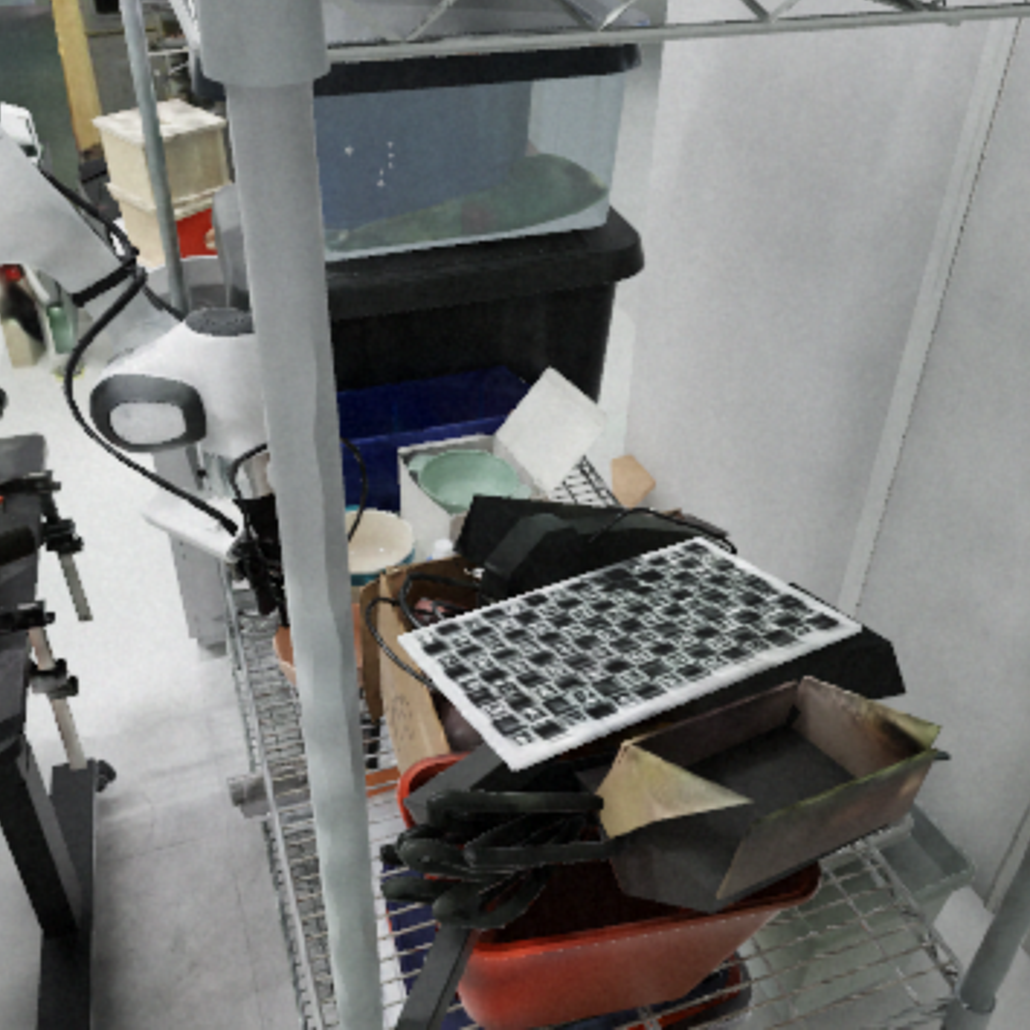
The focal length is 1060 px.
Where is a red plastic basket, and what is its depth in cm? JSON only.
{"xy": [590, 906], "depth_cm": 80.9}
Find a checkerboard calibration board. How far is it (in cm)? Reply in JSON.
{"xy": [561, 633], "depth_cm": 81.8}
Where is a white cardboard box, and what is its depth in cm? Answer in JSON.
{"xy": [538, 448], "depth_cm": 128.9}
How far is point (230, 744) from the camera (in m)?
2.04
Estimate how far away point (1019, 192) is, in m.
1.44
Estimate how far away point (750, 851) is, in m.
0.62
